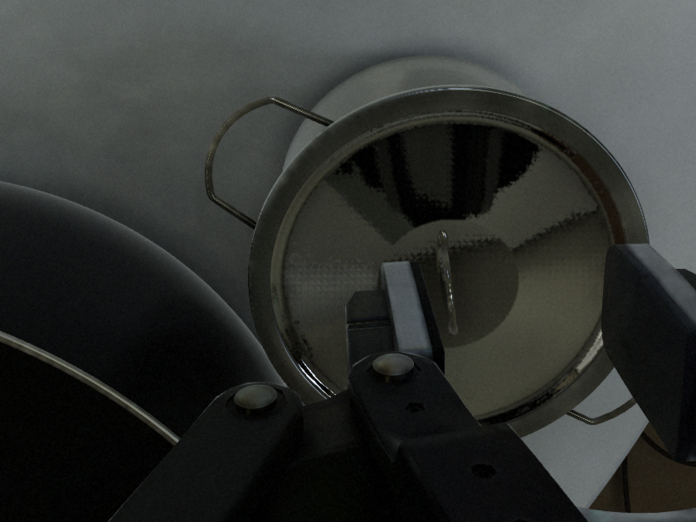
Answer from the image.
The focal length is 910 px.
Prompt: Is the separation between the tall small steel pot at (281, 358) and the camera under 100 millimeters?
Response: nope

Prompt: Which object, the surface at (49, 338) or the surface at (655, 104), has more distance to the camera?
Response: the surface at (655, 104)

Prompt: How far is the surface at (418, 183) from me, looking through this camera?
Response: ~217 millimeters

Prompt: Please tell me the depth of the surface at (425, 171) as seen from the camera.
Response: ~216 millimeters

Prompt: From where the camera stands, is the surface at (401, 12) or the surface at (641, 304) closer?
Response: the surface at (641, 304)

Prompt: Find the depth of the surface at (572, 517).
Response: ~86 millimeters

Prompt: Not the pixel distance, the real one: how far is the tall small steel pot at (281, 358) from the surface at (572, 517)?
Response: ~152 millimeters

